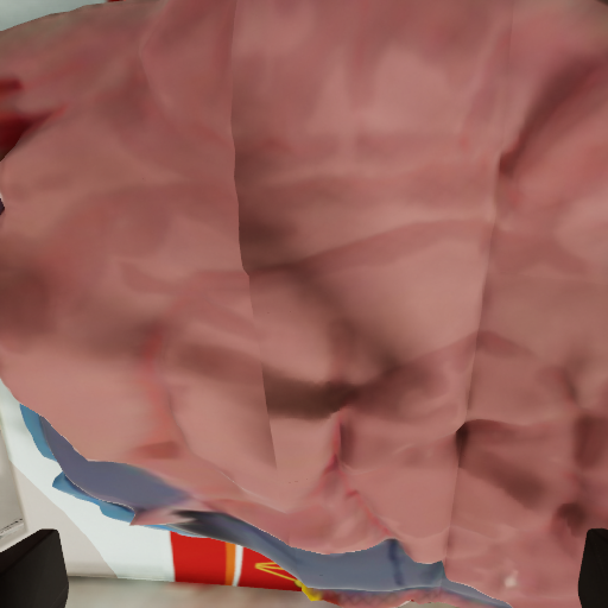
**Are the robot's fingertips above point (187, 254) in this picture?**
Nope

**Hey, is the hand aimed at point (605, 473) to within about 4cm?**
Nope

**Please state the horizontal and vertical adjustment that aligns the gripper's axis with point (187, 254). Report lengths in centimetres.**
2.2cm to the left, 5.1cm up

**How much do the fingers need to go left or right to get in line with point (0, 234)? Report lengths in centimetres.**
5.5cm to the left

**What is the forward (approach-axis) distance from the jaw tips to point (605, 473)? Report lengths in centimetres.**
1.8cm

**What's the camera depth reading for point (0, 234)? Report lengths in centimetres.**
10.9cm

